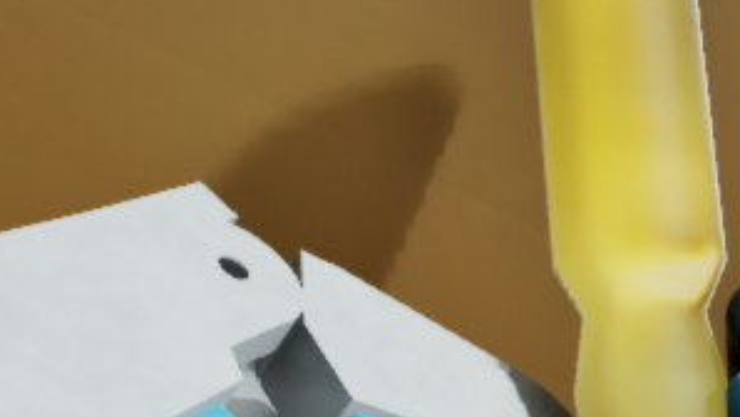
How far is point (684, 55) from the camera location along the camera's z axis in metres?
0.146

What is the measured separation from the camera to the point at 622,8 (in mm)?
146

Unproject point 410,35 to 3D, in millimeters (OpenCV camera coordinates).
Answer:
(5, -20, 182)

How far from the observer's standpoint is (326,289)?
145 mm

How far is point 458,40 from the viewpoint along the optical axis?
0.182 m

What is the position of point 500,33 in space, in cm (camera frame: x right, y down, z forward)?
(1.5, -2.0, 18.1)

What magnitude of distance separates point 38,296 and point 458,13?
0.250 ft

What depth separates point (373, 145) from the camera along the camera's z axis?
0.186m

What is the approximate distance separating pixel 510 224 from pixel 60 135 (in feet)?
0.177

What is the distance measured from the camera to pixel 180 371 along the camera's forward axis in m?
0.121

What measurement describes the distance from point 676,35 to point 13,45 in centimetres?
8.2

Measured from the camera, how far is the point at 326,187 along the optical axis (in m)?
0.189

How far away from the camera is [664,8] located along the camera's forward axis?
5.77 inches

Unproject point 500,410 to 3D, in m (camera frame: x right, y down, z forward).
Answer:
(0.012, 0.018, 0.145)

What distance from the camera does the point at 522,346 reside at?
19.0 centimetres
